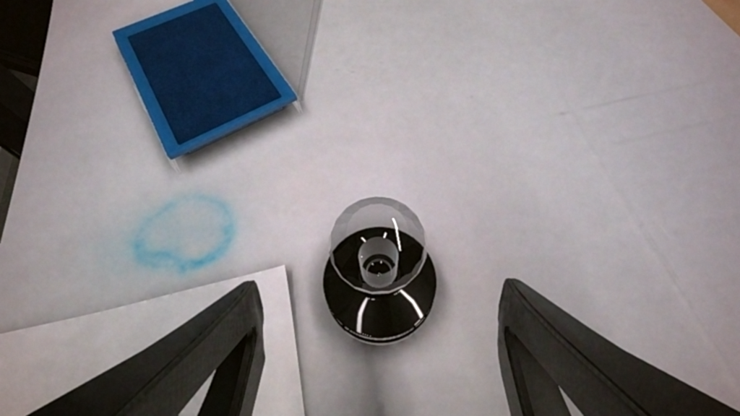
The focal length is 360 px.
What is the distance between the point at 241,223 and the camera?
0.204 m

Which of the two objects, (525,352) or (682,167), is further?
(682,167)

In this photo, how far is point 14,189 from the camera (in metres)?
0.219

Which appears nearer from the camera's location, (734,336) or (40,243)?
(734,336)

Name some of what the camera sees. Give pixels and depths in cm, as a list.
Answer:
- clear handled stamp (393, 279): 11.4 cm

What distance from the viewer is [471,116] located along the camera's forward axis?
233 millimetres

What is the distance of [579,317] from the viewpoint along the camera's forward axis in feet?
0.574

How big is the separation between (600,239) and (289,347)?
0.559ft

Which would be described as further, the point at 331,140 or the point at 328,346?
the point at 331,140

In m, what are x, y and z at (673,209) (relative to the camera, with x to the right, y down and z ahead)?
(0.167, 0.001, 0.199)

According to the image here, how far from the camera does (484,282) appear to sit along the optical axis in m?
0.184

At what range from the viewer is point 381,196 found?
0.687ft

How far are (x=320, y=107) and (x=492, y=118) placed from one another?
11.3cm

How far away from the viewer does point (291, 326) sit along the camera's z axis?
0.175m

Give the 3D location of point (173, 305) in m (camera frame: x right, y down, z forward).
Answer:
(-0.099, 0.049, 0.181)

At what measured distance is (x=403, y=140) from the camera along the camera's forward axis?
0.744 feet

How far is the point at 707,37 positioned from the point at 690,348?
229mm

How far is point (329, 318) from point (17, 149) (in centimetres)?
43.4
